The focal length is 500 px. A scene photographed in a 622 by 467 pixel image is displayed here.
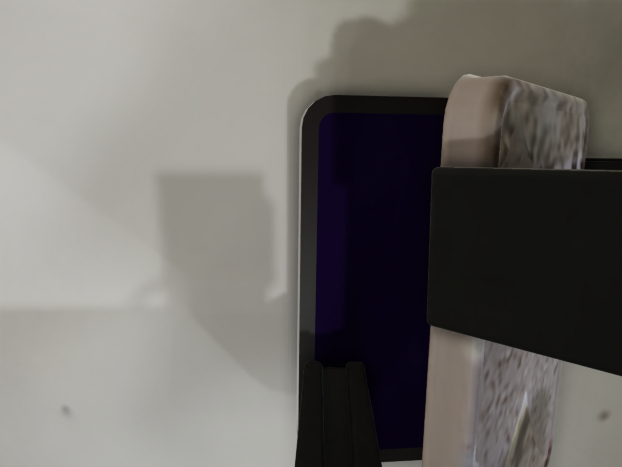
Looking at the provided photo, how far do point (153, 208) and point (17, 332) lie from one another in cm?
5.3

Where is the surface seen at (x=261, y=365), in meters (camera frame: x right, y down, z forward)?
(-0.014, 0.038, 0.145)

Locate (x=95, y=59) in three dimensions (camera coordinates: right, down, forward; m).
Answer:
(-0.056, -0.045, 0.131)

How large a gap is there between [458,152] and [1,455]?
0.156m

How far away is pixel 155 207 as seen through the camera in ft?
0.450

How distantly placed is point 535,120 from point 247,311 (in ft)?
0.294

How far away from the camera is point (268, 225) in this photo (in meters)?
0.138

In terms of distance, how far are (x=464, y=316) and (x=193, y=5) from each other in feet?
0.342

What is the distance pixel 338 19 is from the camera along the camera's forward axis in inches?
5.10

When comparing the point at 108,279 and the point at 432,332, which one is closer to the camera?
the point at 432,332

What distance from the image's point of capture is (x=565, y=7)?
0.425ft

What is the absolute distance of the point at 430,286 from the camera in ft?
0.246

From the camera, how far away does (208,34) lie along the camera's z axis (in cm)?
13.0

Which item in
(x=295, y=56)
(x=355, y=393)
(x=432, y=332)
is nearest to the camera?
(x=432, y=332)

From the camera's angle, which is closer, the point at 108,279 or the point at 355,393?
the point at 355,393

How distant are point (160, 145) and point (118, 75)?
2.1cm

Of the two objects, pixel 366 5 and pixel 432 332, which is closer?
pixel 432 332

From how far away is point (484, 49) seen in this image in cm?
13.1

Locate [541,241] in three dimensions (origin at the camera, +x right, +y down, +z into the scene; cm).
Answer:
(2.9, 0.1, 6.3)

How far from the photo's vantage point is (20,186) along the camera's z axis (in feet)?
0.446

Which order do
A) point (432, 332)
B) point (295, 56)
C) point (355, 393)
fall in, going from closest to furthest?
point (432, 332)
point (355, 393)
point (295, 56)

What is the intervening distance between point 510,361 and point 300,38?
9.2 centimetres

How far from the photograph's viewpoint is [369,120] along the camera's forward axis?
119 millimetres
